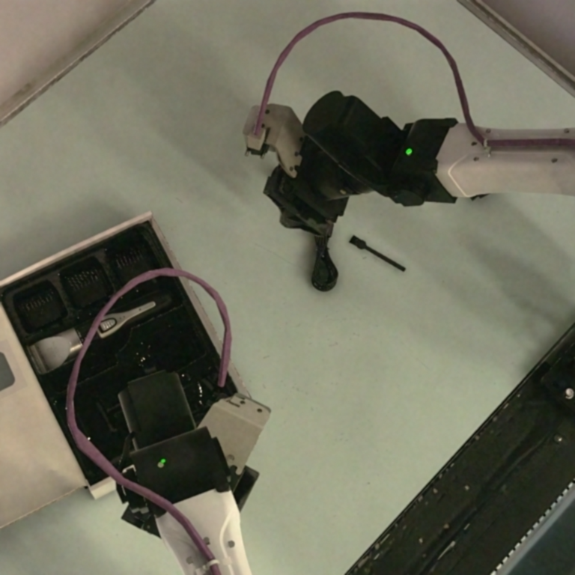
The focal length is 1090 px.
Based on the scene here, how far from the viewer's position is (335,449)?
130.5 cm

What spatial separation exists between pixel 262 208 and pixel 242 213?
0.088ft

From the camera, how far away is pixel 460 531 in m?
1.279

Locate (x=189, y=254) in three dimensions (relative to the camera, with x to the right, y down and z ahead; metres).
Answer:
(-0.123, -0.042, 1.376)

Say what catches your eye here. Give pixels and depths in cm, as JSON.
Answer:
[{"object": "black coiled cable", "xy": [328, 285], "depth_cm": 134.9}, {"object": "small black cleaning brush", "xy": [360, 242], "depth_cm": 139.0}, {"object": "comb attachment", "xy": [96, 293], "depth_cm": 130.1}]

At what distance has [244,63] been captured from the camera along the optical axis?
1471 mm

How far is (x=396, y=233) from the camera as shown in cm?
140.1

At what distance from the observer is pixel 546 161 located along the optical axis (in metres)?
1.001

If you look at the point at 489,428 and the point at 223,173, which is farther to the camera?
the point at 223,173

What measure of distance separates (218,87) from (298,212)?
0.302m

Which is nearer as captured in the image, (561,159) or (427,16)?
(561,159)

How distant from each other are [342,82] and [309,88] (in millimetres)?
46

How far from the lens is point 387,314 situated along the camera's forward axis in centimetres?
136.5

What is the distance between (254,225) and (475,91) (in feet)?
1.182

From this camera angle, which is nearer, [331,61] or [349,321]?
[349,321]

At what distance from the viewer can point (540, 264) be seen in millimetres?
1399

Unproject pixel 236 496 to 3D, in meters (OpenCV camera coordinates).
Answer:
(-0.050, 0.204, 1.063)

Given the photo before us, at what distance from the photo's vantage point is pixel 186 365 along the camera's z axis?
50.10 inches
